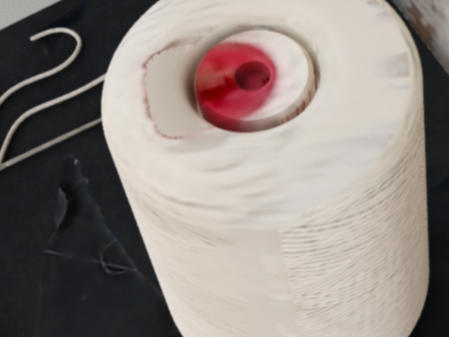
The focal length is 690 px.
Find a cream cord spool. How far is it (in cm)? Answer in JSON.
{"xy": [300, 201], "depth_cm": 18.4}
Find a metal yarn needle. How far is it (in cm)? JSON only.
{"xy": [23, 156], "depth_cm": 42.3}
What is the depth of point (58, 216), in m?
0.401
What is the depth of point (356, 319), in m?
0.248
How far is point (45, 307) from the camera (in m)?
0.375
